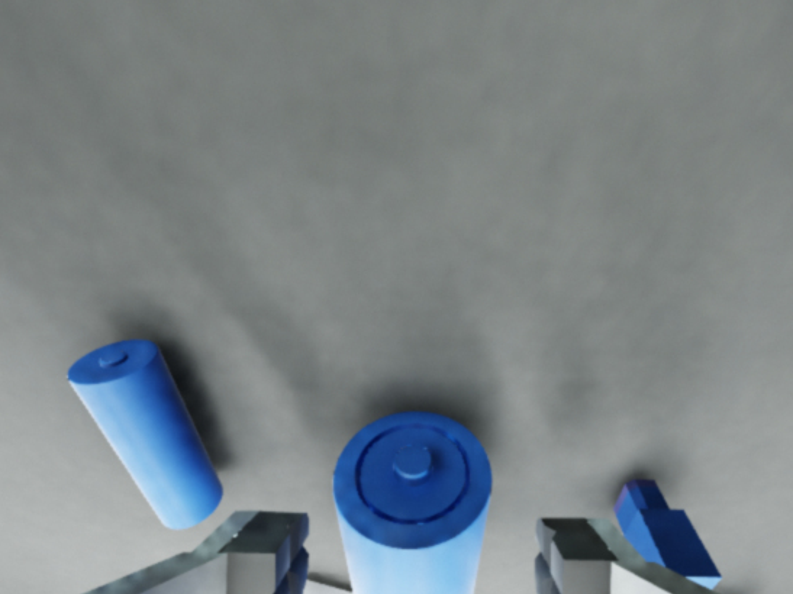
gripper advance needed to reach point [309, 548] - 5 cm.
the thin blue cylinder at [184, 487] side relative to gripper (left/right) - Left.
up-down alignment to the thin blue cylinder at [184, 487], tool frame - 1 cm up.
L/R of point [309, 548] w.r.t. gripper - Left.
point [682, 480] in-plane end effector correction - 8 cm right / 0 cm up.
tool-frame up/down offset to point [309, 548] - 3 cm down.
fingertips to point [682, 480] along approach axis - 3 cm.
